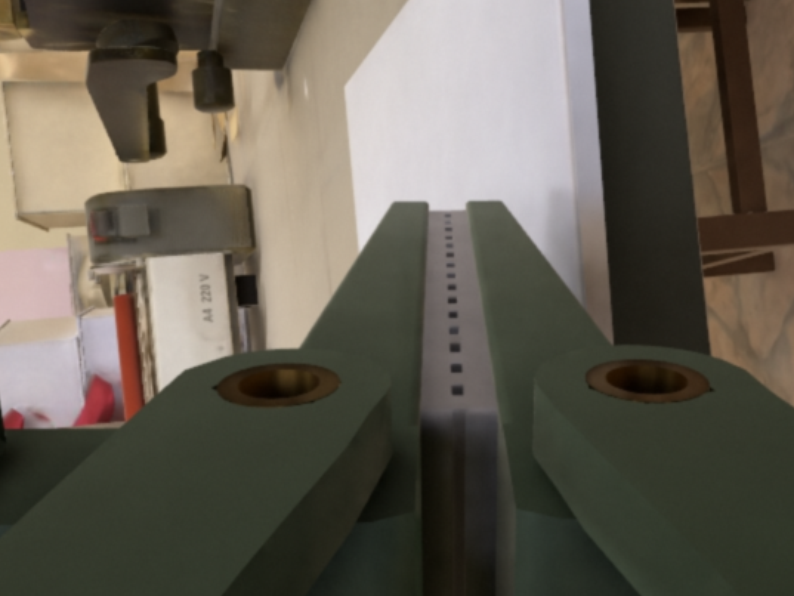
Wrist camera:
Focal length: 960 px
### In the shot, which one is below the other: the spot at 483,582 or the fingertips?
the spot at 483,582

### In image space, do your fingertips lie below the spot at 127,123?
yes

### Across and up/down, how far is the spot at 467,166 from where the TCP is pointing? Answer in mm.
4 millimetres to the right; 10 millimetres up

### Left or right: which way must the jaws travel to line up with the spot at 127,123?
left

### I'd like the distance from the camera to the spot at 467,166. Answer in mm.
approximately 161 millimetres

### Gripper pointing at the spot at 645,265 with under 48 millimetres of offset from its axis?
yes

